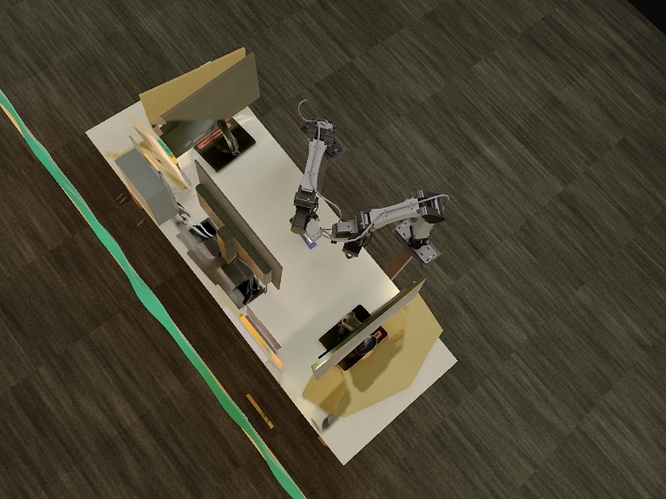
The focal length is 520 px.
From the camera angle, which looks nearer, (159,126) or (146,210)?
(159,126)

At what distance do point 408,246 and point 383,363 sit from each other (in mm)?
505

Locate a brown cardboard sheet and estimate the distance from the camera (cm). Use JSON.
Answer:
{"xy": [387, 380], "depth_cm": 205.2}

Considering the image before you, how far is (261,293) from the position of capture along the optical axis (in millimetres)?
2100

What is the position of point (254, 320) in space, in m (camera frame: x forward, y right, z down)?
(2.009, -0.300, 0.271)

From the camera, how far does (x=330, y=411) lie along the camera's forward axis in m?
1.990

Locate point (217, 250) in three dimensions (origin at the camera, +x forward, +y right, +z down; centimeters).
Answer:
(211.8, -46.7, 0.5)

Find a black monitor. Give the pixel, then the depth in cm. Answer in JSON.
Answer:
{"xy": [204, 116], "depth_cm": 205.3}

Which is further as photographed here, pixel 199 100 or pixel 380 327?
pixel 380 327

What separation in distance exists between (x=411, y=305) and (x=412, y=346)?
170mm

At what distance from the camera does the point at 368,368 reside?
2058 mm

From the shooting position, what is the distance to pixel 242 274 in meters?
2.099

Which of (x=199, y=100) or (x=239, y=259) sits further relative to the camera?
(x=239, y=259)

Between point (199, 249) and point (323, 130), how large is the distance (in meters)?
0.689

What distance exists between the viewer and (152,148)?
1965 mm

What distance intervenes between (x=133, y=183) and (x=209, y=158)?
0.419 meters

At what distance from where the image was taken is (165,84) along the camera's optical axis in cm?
187.2

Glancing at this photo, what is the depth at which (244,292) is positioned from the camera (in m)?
2.093

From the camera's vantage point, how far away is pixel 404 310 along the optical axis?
2.150 metres
